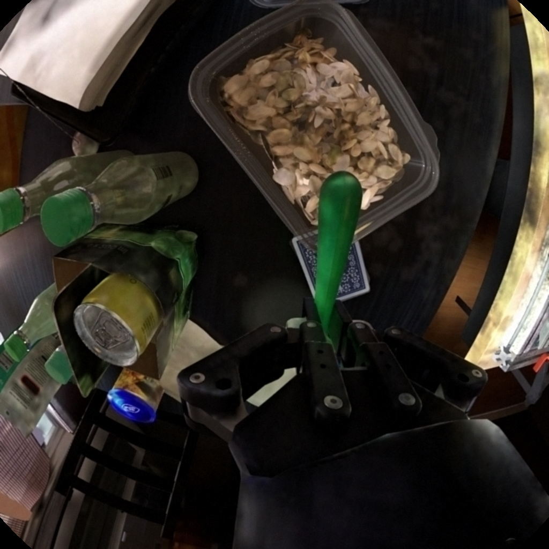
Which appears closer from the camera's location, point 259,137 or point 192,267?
point 259,137

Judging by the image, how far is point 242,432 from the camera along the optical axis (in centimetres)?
6.1

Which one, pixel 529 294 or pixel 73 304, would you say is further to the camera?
pixel 529 294

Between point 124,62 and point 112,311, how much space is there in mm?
211

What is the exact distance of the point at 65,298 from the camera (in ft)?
0.40

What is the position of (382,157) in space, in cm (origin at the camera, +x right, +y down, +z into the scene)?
(8.8, -9.5, 17.9)

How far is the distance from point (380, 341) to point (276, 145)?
0.16 metres

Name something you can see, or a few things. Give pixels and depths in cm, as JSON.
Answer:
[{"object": "green spoon", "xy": [345, 191], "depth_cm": 11.8}, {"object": "black napkin holder tray", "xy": [133, 82], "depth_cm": 15.4}, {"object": "ladder back chair", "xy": [146, 441], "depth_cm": 65.6}, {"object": "bottle", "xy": [175, 179], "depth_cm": 17.5}]

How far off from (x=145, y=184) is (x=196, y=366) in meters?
0.12

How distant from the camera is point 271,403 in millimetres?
74

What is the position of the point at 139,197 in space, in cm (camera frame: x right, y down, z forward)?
(-8.3, -4.8, 13.5)

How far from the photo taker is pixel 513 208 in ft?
0.78

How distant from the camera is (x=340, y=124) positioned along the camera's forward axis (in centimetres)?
17.2

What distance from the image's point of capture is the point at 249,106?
0.545 ft

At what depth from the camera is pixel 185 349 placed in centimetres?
33.3

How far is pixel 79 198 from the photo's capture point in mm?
92

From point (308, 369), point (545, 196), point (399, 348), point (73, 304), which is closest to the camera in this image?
point (308, 369)

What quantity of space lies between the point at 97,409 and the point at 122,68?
940 mm
